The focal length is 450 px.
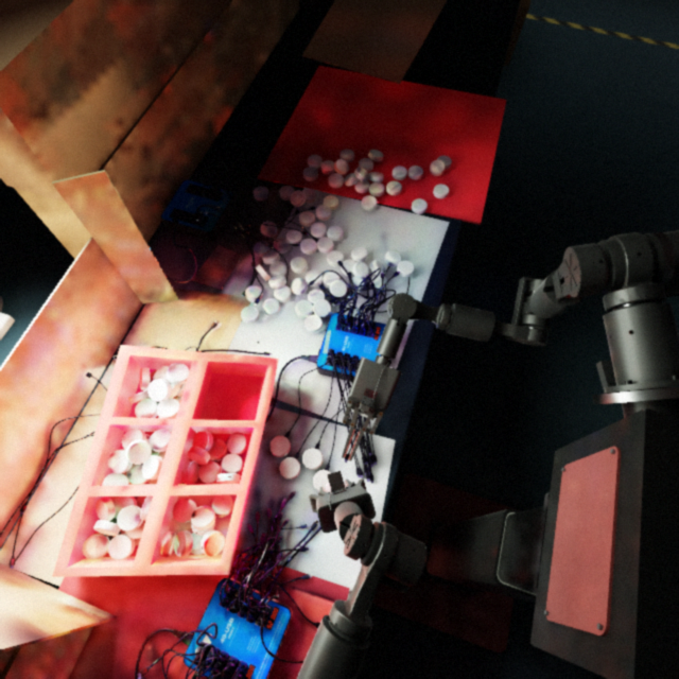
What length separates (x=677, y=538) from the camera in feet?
1.711

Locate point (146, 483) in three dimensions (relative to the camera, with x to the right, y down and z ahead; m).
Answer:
(-0.428, 0.320, 1.005)

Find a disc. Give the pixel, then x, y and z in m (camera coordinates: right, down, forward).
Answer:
(311, 248), at (-0.083, -0.269, 1.339)

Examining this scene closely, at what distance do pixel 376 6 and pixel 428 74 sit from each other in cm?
46.0

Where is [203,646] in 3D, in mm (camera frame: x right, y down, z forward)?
(-259, 585, 861)

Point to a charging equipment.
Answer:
(346,337)

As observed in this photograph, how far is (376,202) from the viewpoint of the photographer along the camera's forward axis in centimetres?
142.0

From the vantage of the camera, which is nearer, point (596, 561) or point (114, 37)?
point (596, 561)

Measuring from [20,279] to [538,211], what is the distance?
7.497ft

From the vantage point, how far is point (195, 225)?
52.61 inches

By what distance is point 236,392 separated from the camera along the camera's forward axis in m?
1.093

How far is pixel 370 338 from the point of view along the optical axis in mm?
1178

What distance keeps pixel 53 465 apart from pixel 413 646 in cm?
127.3

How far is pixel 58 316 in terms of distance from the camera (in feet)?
3.187

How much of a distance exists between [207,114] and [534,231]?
1.664 metres

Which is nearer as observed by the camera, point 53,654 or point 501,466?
point 53,654

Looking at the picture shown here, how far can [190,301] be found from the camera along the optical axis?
1269mm

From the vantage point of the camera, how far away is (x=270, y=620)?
35.38 inches

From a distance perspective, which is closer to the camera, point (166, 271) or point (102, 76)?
point (102, 76)
